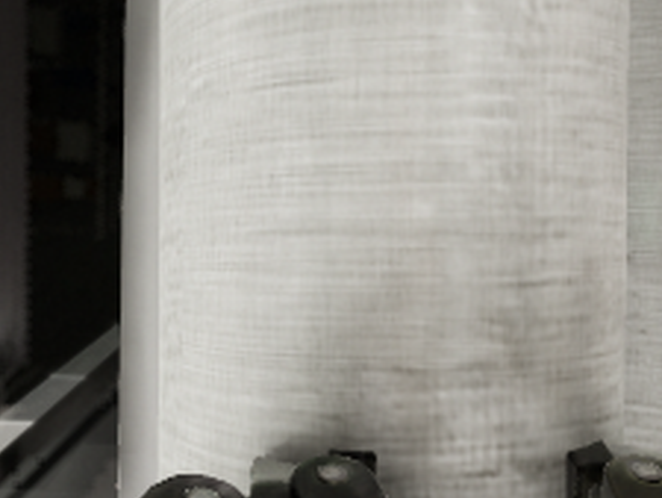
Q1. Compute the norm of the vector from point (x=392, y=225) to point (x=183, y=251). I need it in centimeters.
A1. 4.2

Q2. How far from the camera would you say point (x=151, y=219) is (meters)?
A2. 1.277

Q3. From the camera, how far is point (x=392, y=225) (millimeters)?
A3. 132

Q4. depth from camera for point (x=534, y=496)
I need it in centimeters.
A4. 13.5

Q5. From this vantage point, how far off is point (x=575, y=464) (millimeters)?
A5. 134

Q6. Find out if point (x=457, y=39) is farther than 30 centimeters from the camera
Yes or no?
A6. No.

